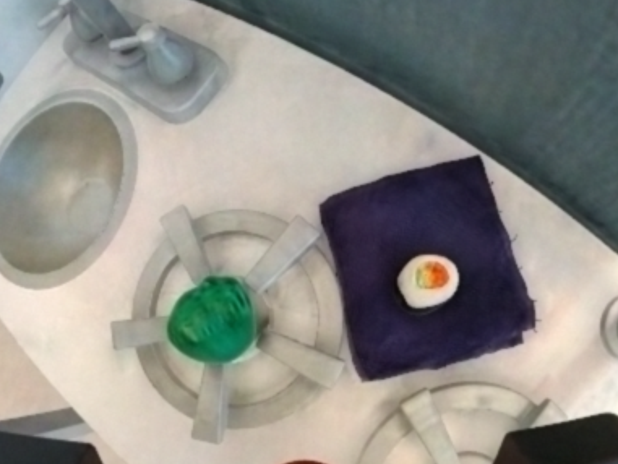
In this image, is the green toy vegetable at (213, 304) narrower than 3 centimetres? no
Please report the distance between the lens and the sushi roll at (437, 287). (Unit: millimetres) about 208 millimetres
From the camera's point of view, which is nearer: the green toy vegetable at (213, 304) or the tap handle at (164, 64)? the green toy vegetable
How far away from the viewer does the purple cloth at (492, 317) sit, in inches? about 9.0 inches
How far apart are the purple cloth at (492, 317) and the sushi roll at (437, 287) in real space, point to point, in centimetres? about 5.0 centimetres
